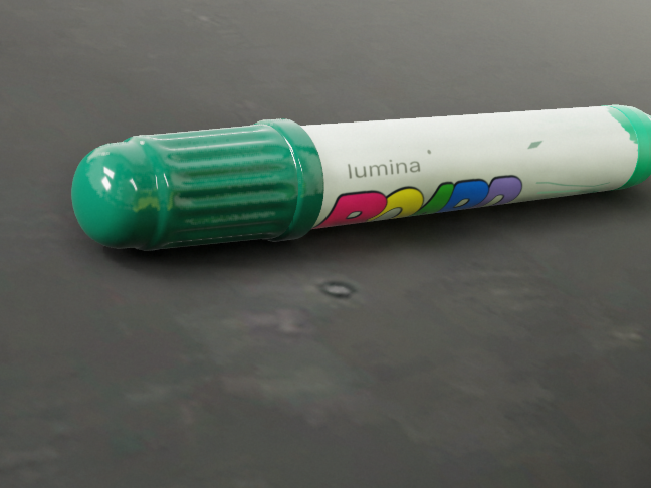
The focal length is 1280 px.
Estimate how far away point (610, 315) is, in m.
0.205
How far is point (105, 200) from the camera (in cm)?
17.1
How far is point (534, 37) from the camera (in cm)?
33.2
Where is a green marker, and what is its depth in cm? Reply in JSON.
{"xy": [387, 182], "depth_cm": 20.0}
